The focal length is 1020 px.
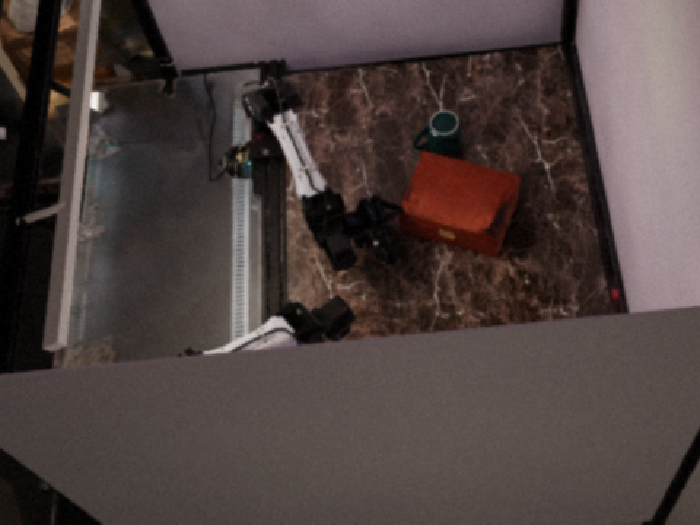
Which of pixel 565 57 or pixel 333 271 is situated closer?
pixel 333 271

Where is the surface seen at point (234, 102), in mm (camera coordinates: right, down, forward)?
(-291, -402, 2571)

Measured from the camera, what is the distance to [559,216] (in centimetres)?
230.3

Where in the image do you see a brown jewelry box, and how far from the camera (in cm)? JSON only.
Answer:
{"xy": [435, 187], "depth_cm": 227.6}

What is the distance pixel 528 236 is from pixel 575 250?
0.108m

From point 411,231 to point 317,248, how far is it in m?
0.221

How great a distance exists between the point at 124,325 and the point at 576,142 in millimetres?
1129

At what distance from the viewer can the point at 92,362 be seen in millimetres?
2268

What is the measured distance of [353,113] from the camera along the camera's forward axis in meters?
2.517

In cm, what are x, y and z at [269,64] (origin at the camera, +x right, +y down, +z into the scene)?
(-20.9, -51.0, 263.4)

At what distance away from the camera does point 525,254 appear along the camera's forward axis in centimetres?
226.7

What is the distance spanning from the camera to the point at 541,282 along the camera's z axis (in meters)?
2.230

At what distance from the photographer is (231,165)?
2.519 meters

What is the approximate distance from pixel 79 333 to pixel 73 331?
15 millimetres

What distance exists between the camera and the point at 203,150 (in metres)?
2.511

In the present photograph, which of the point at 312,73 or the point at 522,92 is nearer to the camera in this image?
the point at 522,92

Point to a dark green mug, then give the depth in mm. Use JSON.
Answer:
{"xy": [444, 123], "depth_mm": 2369}

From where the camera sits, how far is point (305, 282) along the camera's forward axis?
230.3cm

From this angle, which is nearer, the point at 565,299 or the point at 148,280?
the point at 565,299
